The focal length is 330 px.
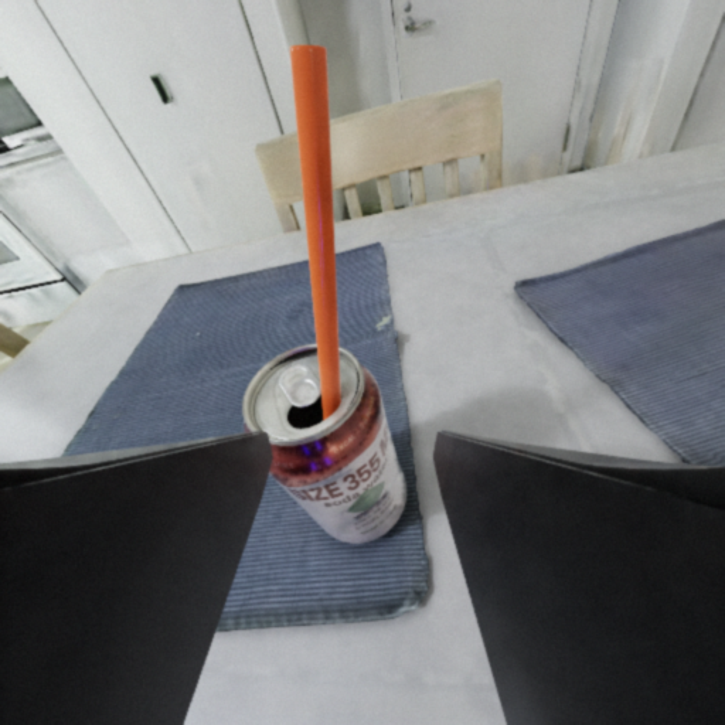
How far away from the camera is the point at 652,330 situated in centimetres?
27.6

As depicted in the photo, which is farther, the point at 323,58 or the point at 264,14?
the point at 264,14

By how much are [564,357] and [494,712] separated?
23.5 centimetres

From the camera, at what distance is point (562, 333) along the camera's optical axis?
0.292m

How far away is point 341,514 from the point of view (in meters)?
0.164

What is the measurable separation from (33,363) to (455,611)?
595 mm

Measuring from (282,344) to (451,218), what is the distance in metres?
0.321

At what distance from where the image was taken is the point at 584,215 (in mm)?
423

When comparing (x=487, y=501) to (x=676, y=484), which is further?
(x=487, y=501)

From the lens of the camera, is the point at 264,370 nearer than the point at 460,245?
Yes

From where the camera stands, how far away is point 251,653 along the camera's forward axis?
0.608 ft

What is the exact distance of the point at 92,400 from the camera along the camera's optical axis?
374mm

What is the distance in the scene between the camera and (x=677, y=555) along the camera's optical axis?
26mm

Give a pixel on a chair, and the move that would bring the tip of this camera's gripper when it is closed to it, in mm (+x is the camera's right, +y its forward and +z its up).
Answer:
(354, 138), offset (-10, 469, 410)

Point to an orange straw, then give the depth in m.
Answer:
[317,106], 0.079 m

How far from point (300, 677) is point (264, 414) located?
147mm

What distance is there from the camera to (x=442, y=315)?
349 millimetres

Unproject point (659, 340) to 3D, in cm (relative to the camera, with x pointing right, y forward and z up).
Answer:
(24.0, 26.8, 1.8)

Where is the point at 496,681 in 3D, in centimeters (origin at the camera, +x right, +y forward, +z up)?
(2.4, 6.0, -5.8)
